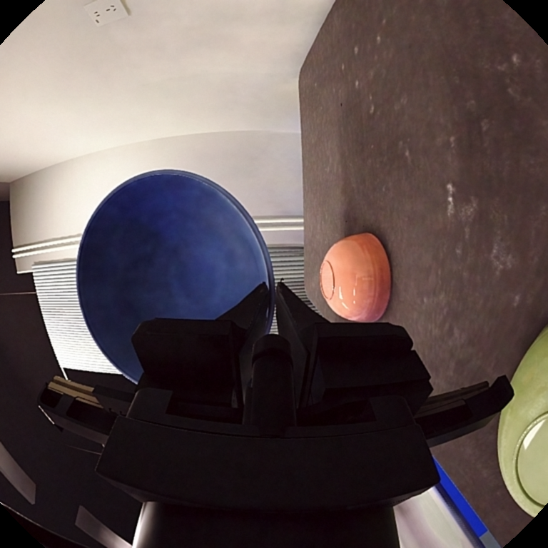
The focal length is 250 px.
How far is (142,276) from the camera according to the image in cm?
19.6

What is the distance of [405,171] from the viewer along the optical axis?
257 millimetres

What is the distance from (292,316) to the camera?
91 millimetres

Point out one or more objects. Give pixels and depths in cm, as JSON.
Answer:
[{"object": "orange-pink bowl", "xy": [364, 298], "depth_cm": 32.4}]

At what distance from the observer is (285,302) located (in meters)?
0.10

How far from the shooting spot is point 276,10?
0.33m

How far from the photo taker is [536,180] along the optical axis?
9.3 centimetres

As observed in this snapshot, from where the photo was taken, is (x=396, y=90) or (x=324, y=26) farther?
(x=324, y=26)

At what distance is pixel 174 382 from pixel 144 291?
0.531 feet

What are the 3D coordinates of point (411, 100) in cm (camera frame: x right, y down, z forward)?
(16.4, -20.8, 21.0)

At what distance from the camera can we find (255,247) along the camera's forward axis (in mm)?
165

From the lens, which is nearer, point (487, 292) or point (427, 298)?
point (487, 292)

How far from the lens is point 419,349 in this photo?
253 millimetres

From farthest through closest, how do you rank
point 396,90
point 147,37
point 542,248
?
1. point 147,37
2. point 396,90
3. point 542,248

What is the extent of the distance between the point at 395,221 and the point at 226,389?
30.9cm

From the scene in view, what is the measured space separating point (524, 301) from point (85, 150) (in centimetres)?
182.1

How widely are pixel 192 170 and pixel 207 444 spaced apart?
4.839 feet

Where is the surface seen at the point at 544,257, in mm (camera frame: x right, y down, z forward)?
(190, -12, 97)
